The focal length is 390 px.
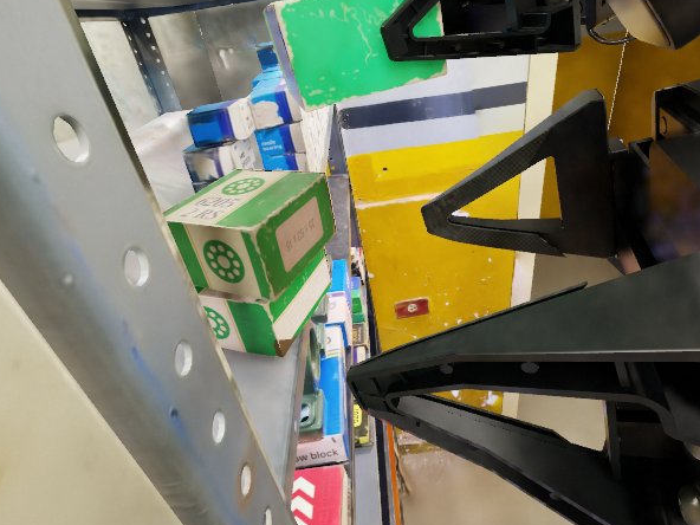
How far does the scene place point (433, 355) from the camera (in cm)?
8.1

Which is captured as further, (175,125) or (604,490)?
(175,125)

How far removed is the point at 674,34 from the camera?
0.071 meters

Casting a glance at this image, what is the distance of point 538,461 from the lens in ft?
0.279

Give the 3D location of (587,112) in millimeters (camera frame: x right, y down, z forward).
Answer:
(84, -54, 133)

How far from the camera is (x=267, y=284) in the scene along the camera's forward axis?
18.7cm

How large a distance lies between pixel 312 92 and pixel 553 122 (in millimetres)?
97

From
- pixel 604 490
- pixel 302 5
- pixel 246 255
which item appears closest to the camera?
pixel 604 490

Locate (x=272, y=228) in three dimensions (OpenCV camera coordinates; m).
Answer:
(-0.036, -0.016, 0.182)

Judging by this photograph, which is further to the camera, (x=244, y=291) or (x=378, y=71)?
(x=244, y=291)

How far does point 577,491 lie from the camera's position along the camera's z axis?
7.9cm

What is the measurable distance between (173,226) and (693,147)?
0.643 feet

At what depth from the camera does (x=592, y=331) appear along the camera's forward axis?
0.057 m

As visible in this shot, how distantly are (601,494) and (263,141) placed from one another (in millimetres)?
334

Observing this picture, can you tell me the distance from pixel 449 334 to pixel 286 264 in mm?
127

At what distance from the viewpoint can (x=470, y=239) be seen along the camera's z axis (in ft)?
0.563

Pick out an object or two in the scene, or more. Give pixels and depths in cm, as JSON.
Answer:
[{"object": "small box", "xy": [273, 144], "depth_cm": 34.7}]

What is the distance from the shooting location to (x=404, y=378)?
0.303ft
